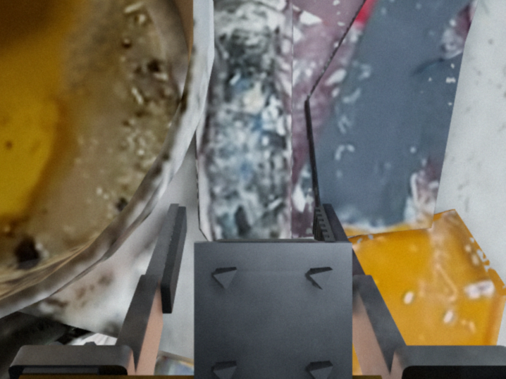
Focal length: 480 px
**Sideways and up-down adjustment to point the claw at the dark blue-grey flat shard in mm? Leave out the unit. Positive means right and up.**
(+54, +49)

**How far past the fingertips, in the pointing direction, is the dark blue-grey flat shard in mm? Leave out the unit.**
41

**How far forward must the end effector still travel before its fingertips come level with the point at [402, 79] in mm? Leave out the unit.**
41

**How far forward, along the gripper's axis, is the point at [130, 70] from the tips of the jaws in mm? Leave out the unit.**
35

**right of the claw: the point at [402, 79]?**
Yep

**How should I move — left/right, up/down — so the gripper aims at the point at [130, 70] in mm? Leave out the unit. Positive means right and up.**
(-53, +55)

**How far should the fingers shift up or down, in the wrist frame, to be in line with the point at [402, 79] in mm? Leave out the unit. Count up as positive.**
+49

